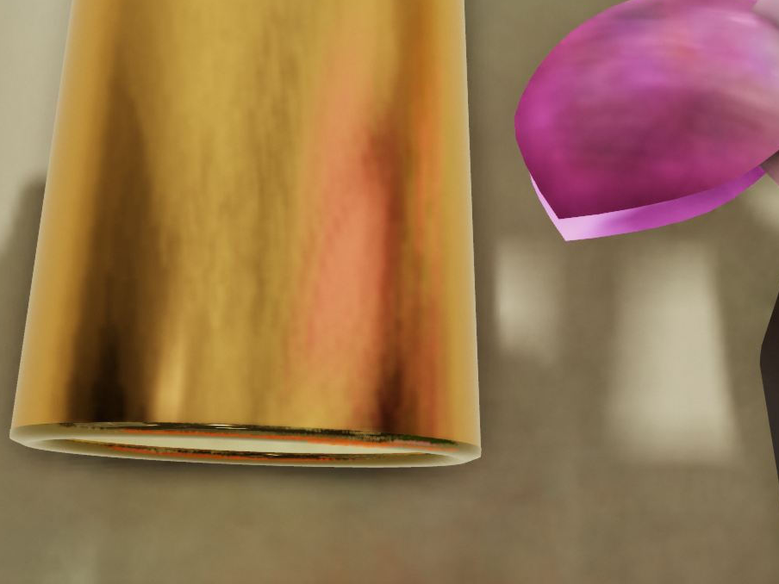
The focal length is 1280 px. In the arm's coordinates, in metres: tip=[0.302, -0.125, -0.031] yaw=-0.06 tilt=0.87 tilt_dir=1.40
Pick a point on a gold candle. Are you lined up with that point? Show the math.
Gold candle: pixel (239, 49)
Where the gripper would land if it went straight down: (291, 288)
Error right in the picture ≈ -0.006 m
Error up in the picture ≈ 0.025 m
Picture right, in the arm's axes = (cos(yaw), sin(yaw)) = (cos(-0.06), sin(-0.06)) = (0.998, -0.060)
Picture up, in the arm's axes = (-sin(yaw), cos(yaw)) = (0.060, 0.998)
Move = error right × picture right + error up × picture up = -0.006 × (0.998, -0.060) + 0.025 × (0.060, 0.998) = (-0.004, 0.025) m
Goal = tip + move = (0.302, -0.125) + (-0.004, 0.025) = (0.298, -0.100) m
Distance to move = √((-0.004)² + 0.025²) = 0.025 m
Lined up (within 0.02 m)? 0.025 ≥ 0.02, so no
